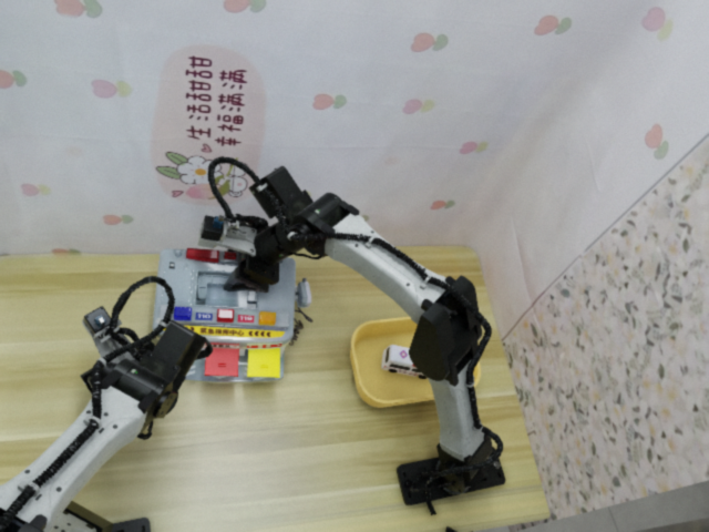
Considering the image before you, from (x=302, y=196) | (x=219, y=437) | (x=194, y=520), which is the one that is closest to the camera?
(x=302, y=196)

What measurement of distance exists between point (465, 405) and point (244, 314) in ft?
1.286

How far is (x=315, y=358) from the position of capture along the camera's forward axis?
45.46 inches

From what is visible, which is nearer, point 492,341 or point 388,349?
point 388,349

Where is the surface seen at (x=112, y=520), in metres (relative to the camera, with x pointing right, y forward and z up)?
(-0.380, 0.946, -0.399)

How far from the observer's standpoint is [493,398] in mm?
1198

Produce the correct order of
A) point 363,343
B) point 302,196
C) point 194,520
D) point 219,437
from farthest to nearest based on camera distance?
point 363,343 > point 219,437 > point 194,520 > point 302,196

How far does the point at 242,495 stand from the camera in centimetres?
100.6

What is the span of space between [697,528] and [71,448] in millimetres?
880

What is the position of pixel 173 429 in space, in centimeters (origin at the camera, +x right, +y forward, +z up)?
(-31.0, 103.3, -28.0)

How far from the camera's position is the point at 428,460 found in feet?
3.597

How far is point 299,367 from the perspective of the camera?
113.9 cm

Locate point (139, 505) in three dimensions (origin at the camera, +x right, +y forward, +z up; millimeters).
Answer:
(-344, 965, -383)

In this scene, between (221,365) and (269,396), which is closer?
(221,365)

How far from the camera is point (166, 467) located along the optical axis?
3.287ft

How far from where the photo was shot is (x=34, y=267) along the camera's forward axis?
1.119 metres

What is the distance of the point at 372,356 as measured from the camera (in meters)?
1.181

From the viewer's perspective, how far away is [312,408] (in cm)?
110.6

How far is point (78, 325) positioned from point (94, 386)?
0.442m

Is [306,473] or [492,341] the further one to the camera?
[492,341]

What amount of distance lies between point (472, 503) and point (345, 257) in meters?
0.546

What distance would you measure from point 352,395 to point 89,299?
0.519 metres

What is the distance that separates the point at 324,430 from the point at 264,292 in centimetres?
28.5
